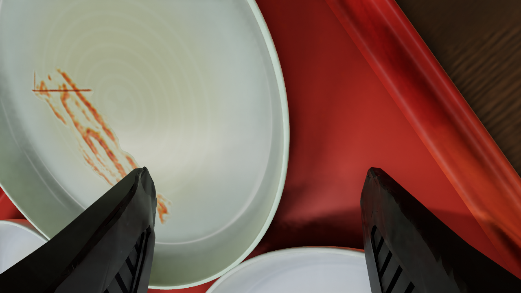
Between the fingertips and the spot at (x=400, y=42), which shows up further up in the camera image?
the spot at (x=400, y=42)

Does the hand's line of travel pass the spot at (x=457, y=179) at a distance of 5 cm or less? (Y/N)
N

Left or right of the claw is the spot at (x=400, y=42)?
right

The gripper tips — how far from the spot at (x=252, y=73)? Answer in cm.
5.8 cm

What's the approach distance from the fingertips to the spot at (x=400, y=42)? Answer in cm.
3.5 cm

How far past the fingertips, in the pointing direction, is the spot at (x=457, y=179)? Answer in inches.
0.7 in

